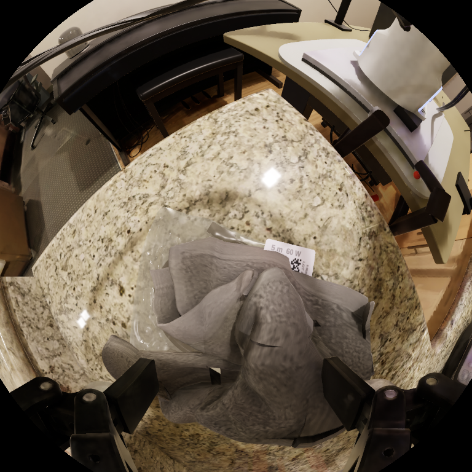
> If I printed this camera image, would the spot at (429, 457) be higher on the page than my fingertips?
Nope.
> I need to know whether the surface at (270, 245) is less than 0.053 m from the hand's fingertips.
nope
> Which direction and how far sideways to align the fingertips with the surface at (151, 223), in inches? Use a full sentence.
Seen from the wrist camera, the surface at (151, 223) is offset from the fingertips by 3.7 in left.
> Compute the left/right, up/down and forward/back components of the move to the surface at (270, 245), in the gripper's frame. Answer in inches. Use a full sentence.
The hand-frame displacement from the fingertips to the surface at (270, 245) is 1.1 in right, 2.9 in up and 2.6 in forward.
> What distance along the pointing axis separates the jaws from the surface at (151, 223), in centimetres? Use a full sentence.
The forward offset of the surface at (151, 223) from the gripper's fingertips along the gripper's pointing direction is 9.3 cm.
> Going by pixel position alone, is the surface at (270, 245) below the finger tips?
Nope.
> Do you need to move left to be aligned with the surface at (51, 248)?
yep
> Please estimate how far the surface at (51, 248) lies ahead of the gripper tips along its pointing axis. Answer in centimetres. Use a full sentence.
The fingertips would come level with the surface at (51, 248) after a forward move of 9.2 cm.
